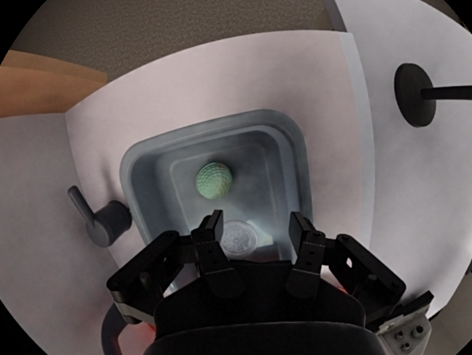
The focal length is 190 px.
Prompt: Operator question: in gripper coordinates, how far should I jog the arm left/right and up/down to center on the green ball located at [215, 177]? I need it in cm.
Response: left 4.1cm, up 2.9cm

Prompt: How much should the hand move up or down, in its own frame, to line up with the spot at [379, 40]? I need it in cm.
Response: up 19.0cm

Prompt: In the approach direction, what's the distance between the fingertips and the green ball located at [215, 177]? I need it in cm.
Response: 4.0cm

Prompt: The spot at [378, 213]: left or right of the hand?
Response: right

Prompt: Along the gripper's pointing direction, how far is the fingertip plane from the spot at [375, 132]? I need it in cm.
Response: 2.7cm

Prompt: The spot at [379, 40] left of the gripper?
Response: no

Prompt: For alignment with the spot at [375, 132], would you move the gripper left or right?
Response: right

